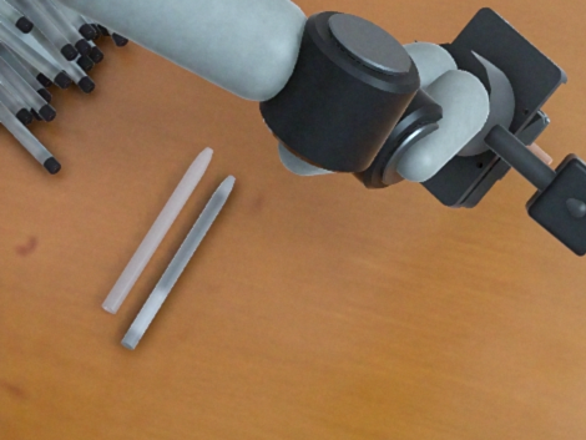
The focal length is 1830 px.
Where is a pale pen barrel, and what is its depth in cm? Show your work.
Position in the image: (116, 299)
Endpoints: (107, 311), (210, 148)
Size in the image = sqrt((210 - 107)^2 + (311 - 148)^2) = 193 px
Physical size ≈ 12.7 cm
Distance from the camera = focal length * physical size / size in the image = 1830 * 12.7 / 193 = 120.4 cm
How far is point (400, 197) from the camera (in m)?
1.164
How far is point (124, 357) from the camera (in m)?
1.120
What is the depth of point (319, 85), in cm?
87.6
